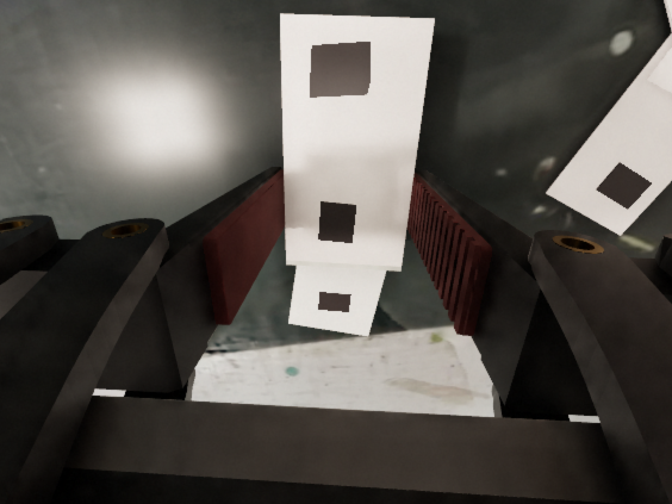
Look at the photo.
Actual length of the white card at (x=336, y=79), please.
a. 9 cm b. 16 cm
a
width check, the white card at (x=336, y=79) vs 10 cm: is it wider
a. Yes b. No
b
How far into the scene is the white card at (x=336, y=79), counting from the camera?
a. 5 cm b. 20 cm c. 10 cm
c
